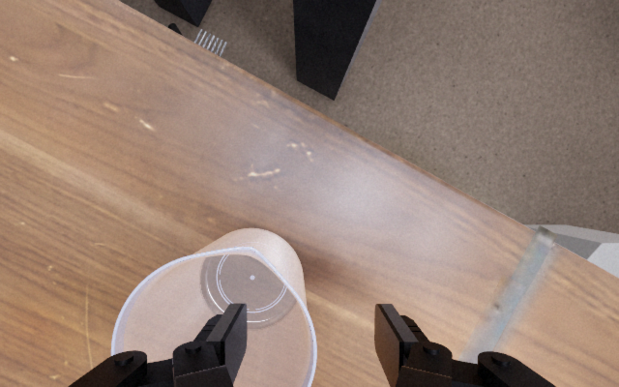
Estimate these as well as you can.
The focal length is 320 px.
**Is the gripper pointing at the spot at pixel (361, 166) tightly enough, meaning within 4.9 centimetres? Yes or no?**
No.

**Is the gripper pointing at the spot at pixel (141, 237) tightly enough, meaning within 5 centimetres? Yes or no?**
No.

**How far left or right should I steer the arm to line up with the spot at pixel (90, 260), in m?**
Left 0.145 metres.

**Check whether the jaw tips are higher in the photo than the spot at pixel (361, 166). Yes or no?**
No.

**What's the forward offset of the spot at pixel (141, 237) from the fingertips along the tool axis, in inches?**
2.9 inches.

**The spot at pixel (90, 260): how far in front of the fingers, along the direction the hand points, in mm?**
72 millimetres.

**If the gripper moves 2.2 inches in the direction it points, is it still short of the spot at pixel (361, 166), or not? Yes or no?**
Yes.

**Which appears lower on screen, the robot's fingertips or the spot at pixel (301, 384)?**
The spot at pixel (301, 384).

